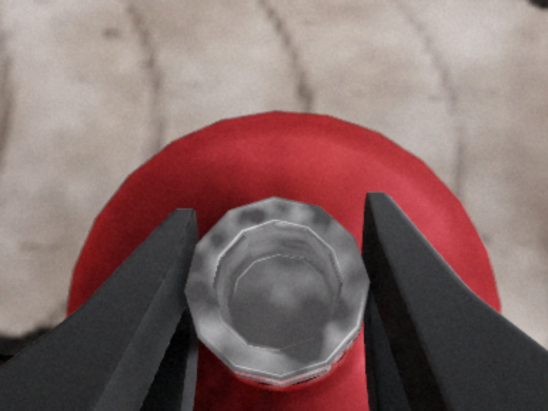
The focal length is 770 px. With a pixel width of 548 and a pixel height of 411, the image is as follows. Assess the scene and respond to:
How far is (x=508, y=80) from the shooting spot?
0.39 meters

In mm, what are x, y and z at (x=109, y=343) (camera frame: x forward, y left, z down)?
(74, 16, 13)

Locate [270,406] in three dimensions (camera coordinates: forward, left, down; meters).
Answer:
(0.122, 0.001, 0.032)

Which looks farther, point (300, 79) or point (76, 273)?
point (300, 79)

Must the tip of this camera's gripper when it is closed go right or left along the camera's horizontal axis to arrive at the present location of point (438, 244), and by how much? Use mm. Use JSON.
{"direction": "right", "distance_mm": 28}

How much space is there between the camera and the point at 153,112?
38.8 centimetres

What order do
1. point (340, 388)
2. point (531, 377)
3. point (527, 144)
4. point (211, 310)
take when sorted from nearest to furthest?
point (531, 377) < point (211, 310) < point (340, 388) < point (527, 144)

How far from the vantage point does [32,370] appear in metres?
0.07

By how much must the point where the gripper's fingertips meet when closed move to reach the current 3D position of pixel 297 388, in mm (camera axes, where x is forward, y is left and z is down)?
(6, -3, 25)

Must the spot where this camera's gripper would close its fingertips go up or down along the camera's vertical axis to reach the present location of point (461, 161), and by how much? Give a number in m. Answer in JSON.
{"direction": "up", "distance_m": 0.026}

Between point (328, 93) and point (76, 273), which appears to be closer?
point (76, 273)

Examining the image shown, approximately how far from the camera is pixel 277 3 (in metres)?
0.40

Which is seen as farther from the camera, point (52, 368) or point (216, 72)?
point (216, 72)

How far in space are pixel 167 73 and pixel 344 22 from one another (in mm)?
95

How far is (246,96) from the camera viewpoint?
1.275 ft

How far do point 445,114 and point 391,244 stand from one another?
30.8cm

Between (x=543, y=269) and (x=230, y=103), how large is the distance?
0.17m

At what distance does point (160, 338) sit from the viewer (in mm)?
88

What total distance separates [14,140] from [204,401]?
295 mm

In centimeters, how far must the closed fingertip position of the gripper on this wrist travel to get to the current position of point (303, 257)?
0.6

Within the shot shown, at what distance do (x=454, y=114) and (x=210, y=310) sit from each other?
0.31m

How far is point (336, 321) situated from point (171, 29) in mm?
324

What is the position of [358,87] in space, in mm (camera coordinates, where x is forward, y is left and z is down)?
(388, -43, -60)

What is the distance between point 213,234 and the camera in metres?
0.10

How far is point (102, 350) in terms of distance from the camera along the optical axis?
73 millimetres

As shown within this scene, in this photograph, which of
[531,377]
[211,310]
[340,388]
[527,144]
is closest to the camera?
[531,377]

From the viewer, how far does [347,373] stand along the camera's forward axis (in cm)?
12.2
